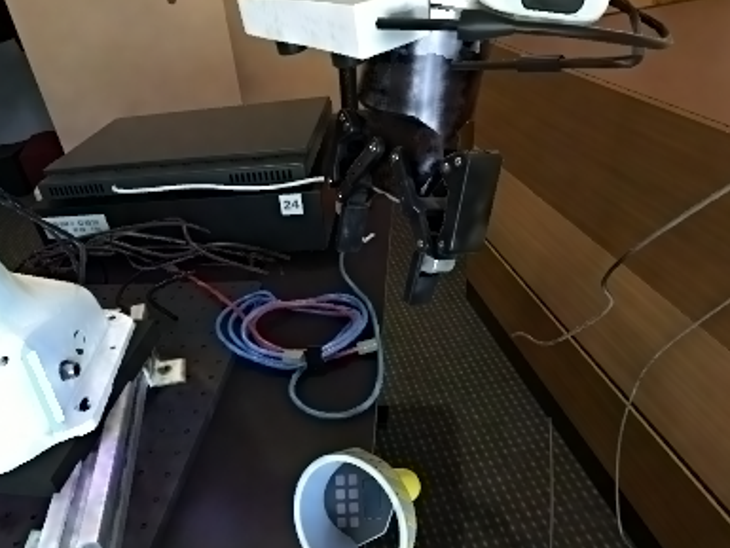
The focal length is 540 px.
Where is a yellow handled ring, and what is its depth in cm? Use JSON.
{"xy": [328, 524], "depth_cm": 39.0}
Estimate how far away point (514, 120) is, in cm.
126.4
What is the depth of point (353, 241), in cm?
42.9
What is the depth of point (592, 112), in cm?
96.9
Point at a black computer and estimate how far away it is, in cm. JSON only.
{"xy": [219, 156], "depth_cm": 72.6}
